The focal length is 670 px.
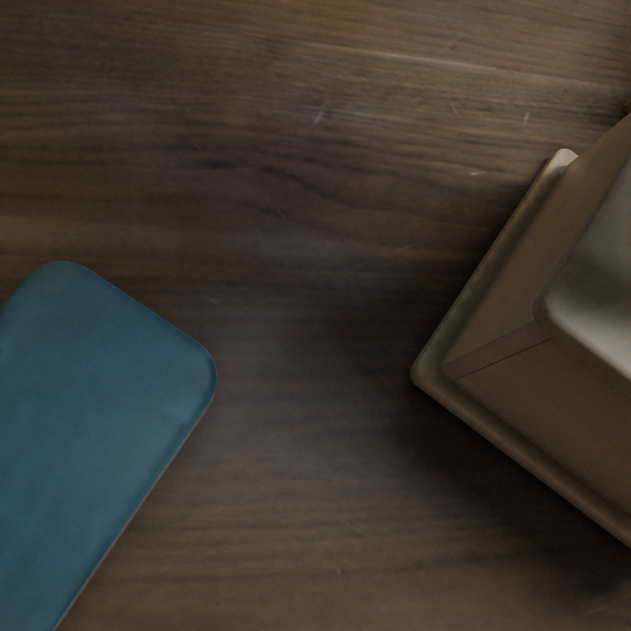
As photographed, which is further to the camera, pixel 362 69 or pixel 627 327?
pixel 362 69

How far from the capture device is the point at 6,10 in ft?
0.989

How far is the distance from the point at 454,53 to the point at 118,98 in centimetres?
17.4

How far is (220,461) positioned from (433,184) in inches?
6.53

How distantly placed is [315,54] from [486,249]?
0.421ft

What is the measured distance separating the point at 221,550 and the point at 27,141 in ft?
0.619

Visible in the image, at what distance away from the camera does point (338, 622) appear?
26.2 cm

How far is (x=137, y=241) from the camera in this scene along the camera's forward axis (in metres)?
0.286

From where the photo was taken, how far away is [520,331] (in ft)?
0.733

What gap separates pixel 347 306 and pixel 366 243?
0.032 m

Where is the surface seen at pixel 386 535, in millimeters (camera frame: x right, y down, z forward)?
(29, 90, 275)

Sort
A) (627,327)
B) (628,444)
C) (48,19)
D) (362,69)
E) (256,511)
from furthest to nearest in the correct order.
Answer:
(362,69)
(48,19)
(256,511)
(628,444)
(627,327)

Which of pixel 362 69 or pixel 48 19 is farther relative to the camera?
pixel 362 69

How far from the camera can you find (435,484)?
0.286m

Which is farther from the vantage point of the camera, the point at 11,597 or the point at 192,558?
the point at 192,558

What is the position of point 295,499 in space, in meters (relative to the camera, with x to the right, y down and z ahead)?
(-0.008, 0.075, 0.271)

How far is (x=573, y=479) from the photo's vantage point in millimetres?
290

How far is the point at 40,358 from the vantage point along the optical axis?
21.8 centimetres

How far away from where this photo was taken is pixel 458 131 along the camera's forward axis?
0.338 metres

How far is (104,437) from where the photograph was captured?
216 millimetres

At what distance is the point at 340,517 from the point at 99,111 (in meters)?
0.205

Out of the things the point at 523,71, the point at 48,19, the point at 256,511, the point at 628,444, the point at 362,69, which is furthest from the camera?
the point at 523,71

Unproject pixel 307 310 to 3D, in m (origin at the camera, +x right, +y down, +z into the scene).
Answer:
(-0.003, -0.002, 0.294)
